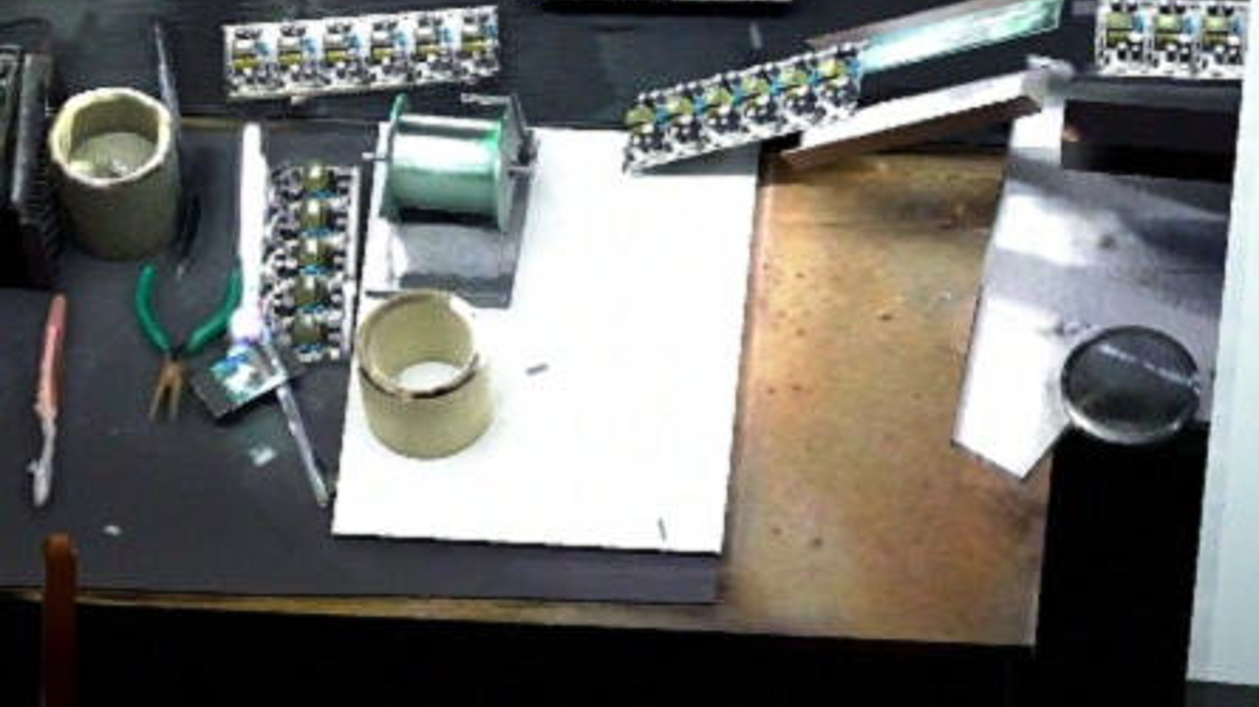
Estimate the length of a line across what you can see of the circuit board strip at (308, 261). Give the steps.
Real span ≈ 6.9 cm
Opposite edges: (260, 258), (355, 264)
Apparent span = √((355 − 260)² + (264 − 258)²) = 95 px
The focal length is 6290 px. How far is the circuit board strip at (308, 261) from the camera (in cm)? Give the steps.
Distance = focal length × real span / apparent span = 6290 × 6.9 / 95 = 456.9 cm
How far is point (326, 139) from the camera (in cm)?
459.4
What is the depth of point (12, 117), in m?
4.483
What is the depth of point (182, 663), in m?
5.221
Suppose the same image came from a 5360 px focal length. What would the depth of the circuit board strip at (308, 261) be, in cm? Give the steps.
Distance = focal length × real span / apparent span = 5360 × 6.9 / 95 = 389.3 cm
